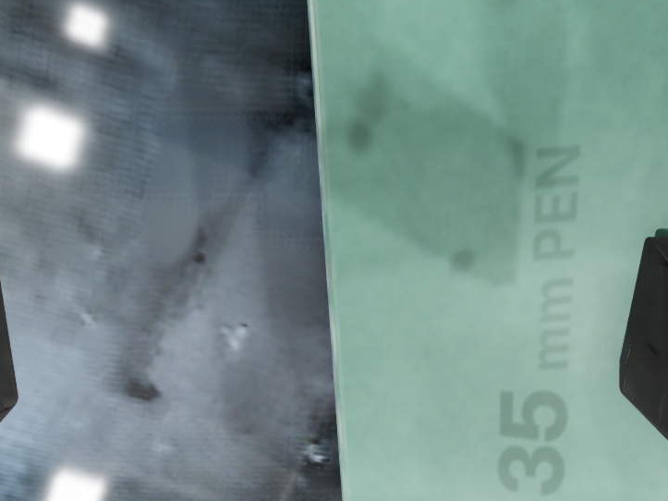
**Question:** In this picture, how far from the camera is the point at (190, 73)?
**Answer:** 14.4 cm.

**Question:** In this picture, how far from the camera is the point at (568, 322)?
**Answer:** 10.7 cm.

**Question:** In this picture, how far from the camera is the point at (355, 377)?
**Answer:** 10.9 cm.

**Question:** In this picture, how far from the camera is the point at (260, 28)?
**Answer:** 14.1 cm.

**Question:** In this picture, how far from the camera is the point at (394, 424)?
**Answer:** 11.2 cm.

